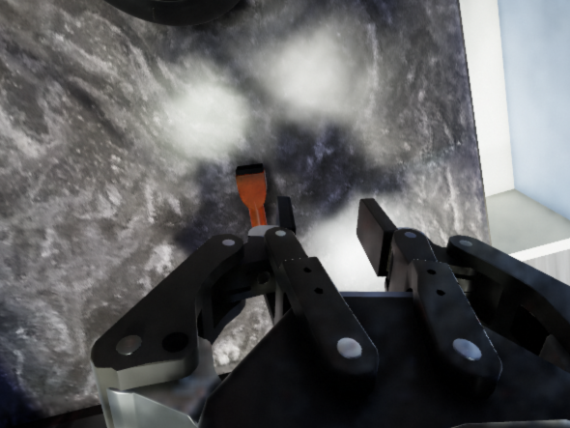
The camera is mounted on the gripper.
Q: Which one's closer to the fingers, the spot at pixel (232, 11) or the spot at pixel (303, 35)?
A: The spot at pixel (303, 35)
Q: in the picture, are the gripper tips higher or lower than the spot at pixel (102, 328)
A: Higher
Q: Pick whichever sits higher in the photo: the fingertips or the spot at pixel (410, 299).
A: The fingertips
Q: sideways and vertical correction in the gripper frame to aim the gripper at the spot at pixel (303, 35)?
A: Left 6mm, up 88mm
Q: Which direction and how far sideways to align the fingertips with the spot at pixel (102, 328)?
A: Left 164mm
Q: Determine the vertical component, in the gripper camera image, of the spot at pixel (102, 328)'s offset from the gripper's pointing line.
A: Down 130mm
